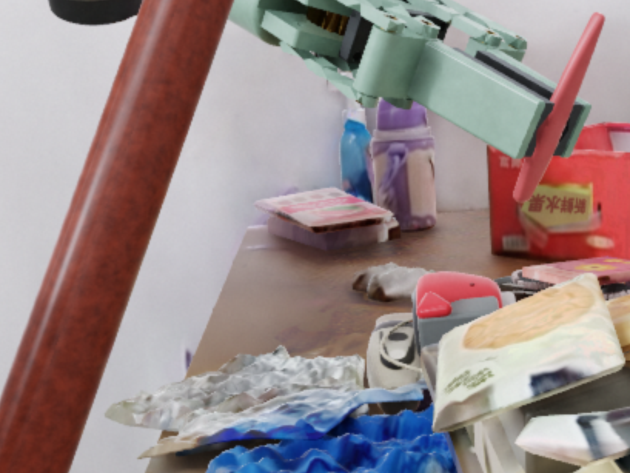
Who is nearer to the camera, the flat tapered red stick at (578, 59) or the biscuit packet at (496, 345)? flat tapered red stick
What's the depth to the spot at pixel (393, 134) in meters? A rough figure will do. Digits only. 1.23
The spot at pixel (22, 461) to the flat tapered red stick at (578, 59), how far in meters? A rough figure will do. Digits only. 0.22
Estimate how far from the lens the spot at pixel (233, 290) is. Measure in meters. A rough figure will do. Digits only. 1.04
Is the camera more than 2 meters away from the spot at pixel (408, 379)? No
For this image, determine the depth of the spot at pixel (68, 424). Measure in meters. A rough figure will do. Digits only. 0.26
